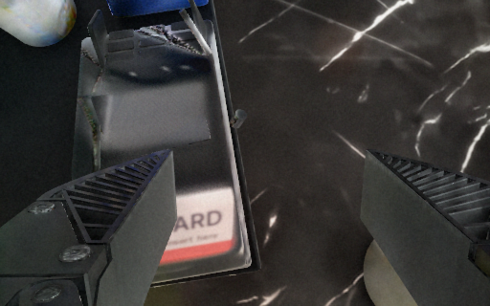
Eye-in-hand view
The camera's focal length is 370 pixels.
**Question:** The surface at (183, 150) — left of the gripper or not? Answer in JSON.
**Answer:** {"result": true}

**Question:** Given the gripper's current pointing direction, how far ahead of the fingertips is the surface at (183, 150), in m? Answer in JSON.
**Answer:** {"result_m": 0.046}

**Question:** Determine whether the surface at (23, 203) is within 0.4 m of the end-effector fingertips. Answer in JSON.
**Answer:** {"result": true}

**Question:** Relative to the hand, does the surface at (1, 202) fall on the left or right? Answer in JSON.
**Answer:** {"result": "left"}

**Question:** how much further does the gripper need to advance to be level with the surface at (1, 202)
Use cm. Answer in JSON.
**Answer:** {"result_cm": 9.2}

